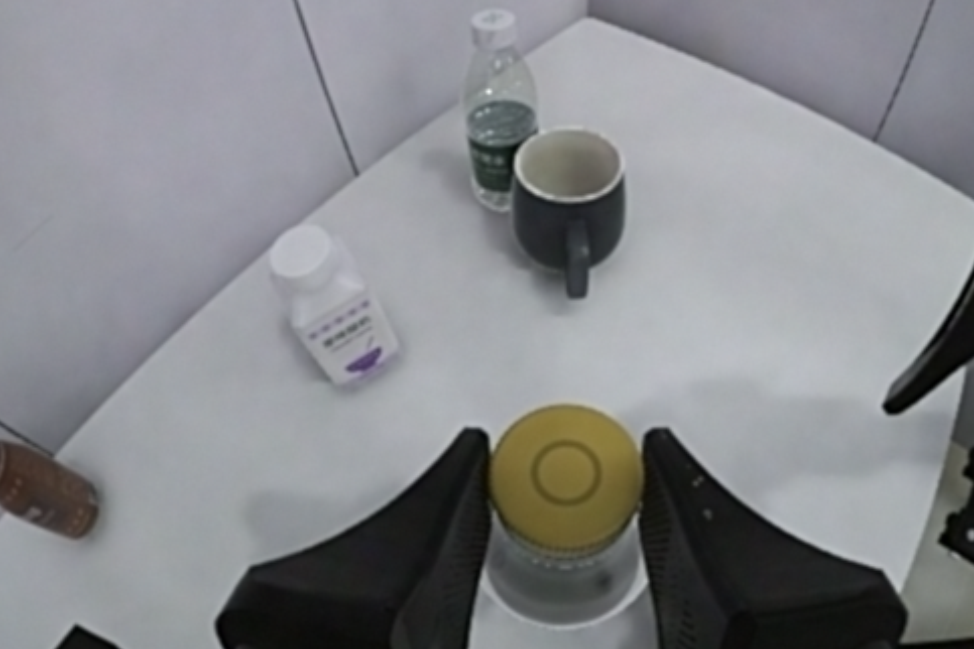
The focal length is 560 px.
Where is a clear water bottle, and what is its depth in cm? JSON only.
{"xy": [503, 77], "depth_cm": 38.2}
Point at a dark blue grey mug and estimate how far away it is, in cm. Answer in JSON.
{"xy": [563, 210], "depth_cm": 38.1}
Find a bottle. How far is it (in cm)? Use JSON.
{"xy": [549, 504], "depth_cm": 9.4}
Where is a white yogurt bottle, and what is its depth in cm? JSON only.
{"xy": [341, 307], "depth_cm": 31.9}
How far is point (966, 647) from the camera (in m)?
0.42
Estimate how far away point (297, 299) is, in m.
0.30
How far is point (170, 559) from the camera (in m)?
0.29
